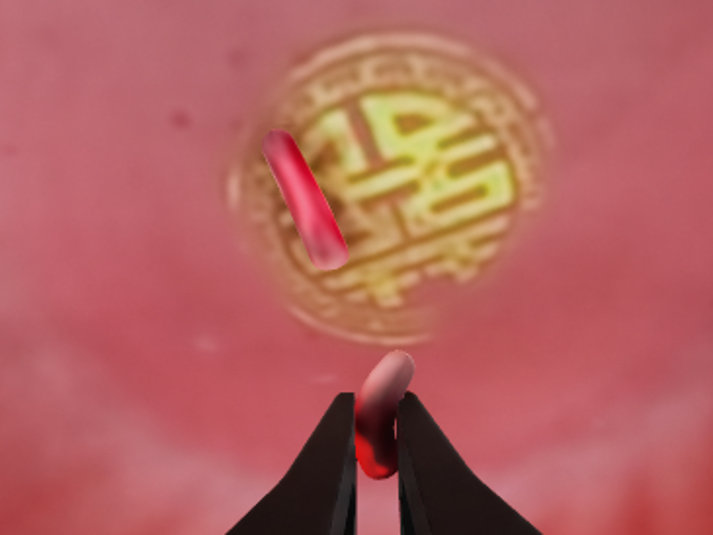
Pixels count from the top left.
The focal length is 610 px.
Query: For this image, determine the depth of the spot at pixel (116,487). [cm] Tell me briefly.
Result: I'd say 16.1cm.
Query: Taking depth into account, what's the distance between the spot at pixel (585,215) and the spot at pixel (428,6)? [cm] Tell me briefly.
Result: It's about 5.6cm.
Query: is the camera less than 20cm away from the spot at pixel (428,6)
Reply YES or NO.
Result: YES
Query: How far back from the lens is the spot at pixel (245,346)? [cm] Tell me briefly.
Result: Estimated at 15.3cm.
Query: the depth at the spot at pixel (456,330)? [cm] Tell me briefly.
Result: 14.9cm from the camera.
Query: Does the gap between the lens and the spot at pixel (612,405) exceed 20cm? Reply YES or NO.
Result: NO
